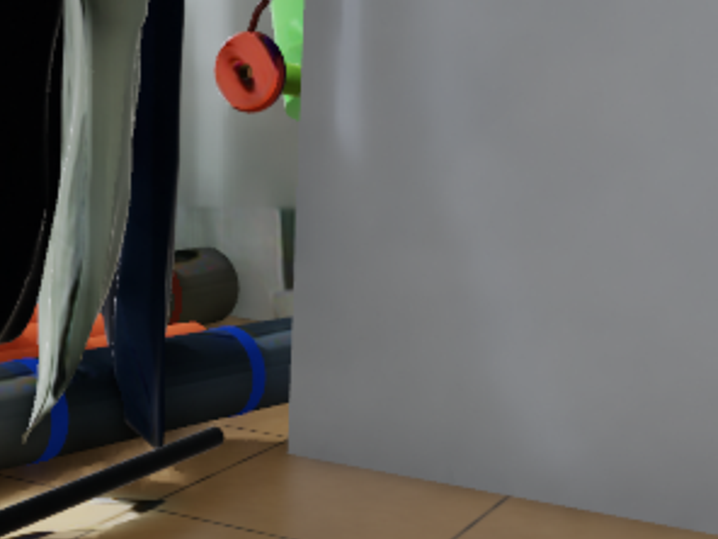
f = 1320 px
Q: Give me the range from the camera to pixel column 498, row 440. No need to be exact.
A: 1.4 meters
Q: In this picture, how far from the camera is pixel column 141, row 241? No need to be exact.
A: 1.4 meters
Q: Pixel column 544, row 32 closer than 0.6 meters to the lens?
A: No
Q: Can you tell how far pixel column 44, row 76 is from the camera? No need to be exact.
A: 1.2 meters
